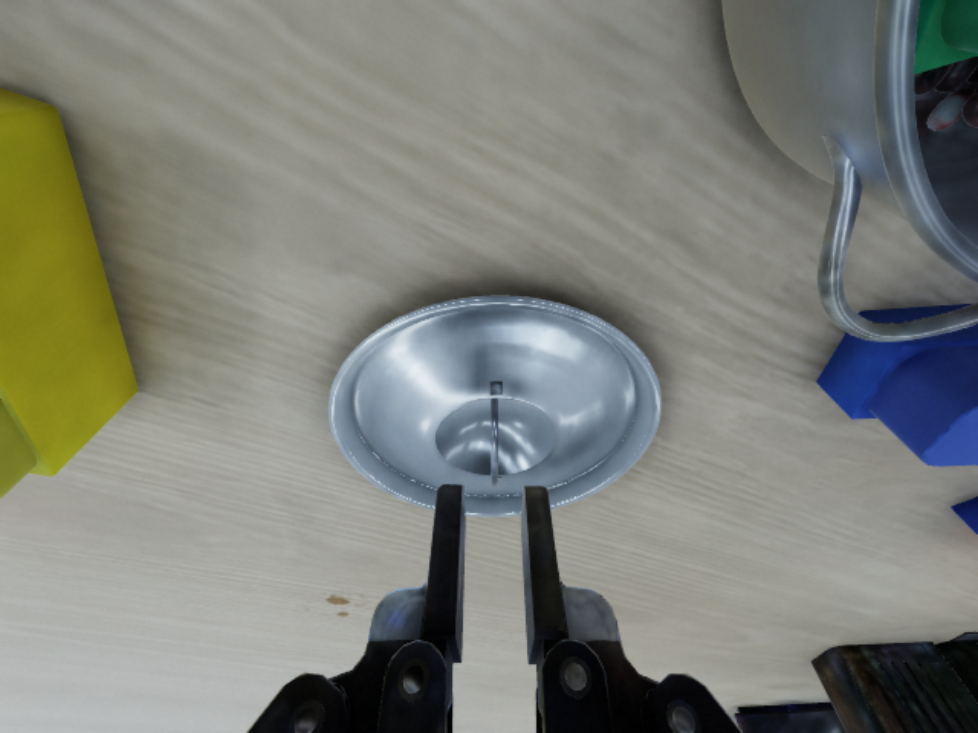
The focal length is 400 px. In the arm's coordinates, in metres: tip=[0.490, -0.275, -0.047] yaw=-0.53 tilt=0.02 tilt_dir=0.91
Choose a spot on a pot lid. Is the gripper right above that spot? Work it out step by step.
Pot lid: pixel (592, 393)
Spot straight below the gripper: (491, 446)
Offset right in the picture ≈ 0.036 m
Offset up in the picture ≈ 0.010 m
Picture right, in the arm's axes = (cos(yaw), sin(yaw)) = (cos(-0.53), sin(-0.53)) = (0.863, -0.506)
Picture up, in the arm's axes = (-sin(yaw), cos(yaw)) = (0.506, 0.863)
Move = offset right × picture right + offset up × picture up = 0.036 × (0.863, -0.506) + 0.010 × (0.506, 0.863) = (0.036, -0.010) m
Target = tip + move = (0.490, -0.275) + (0.036, -0.010) = (0.526, -0.285) m
Length of the move = √(0.036² + (-0.010)²) = 0.037 m
Lined up (within 0.02 m)? 0.037 ≥ 0.02, so no
